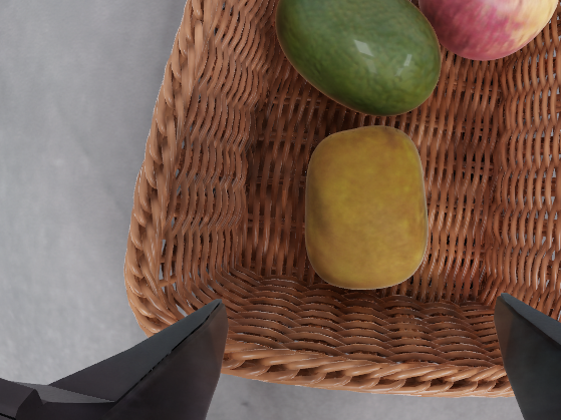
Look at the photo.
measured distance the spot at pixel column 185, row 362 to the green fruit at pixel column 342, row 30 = 140mm
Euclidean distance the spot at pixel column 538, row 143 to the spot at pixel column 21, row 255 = 286mm
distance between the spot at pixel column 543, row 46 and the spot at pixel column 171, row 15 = 211mm
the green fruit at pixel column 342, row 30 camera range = 177mm
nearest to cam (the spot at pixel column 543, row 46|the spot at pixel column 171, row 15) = the spot at pixel column 543, row 46
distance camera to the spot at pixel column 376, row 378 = 169mm
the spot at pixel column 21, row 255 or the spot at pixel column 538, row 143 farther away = the spot at pixel column 21, row 255
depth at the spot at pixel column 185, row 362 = 102mm
